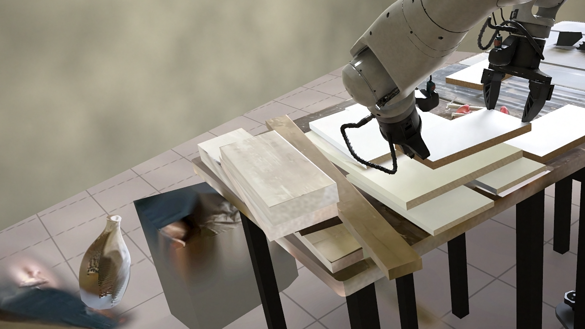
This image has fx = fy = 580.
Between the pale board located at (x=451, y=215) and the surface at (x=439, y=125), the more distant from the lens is the surface at (x=439, y=125).
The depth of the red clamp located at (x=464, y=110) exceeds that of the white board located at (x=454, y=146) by 281 millimeters.
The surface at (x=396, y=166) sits 941 millimeters from the camera.
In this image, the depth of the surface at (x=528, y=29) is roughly 1089 millimeters.
